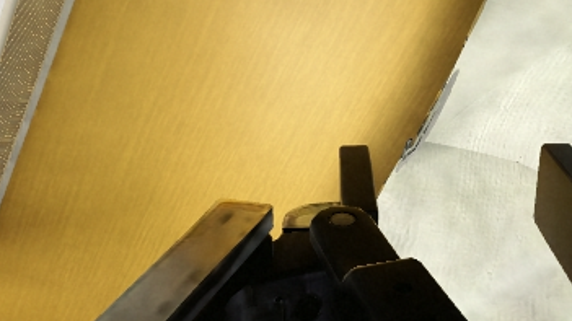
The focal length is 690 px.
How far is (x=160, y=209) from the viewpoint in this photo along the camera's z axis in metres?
0.48

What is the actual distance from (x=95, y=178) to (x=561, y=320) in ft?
1.06

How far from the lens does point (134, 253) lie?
50.6 cm

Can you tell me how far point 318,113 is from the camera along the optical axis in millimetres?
442

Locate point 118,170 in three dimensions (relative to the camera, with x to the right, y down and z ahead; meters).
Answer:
(-0.109, 0.006, 0.461)

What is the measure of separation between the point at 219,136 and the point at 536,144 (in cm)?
20.5

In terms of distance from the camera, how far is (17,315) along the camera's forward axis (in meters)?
0.54

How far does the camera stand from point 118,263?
0.51m

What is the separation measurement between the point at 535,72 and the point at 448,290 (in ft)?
0.49

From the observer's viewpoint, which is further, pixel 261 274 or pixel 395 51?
pixel 395 51

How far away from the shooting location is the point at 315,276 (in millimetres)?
121

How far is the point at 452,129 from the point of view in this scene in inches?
16.34

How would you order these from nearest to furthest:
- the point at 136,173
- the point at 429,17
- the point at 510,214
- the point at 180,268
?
the point at 180,268 → the point at 429,17 → the point at 510,214 → the point at 136,173

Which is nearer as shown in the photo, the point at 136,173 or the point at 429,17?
the point at 429,17

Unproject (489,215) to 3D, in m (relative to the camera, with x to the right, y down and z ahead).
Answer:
(0.130, 0.035, 0.431)

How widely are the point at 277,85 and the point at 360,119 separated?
0.198 feet

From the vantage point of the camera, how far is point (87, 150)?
1.479 ft

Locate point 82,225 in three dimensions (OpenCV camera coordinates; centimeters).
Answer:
(-13.9, 4.4, 48.8)

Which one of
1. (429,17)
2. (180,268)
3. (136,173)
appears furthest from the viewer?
(136,173)

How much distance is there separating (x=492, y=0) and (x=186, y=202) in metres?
0.25

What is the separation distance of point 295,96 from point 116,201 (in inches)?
5.66

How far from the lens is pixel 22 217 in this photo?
48.1cm
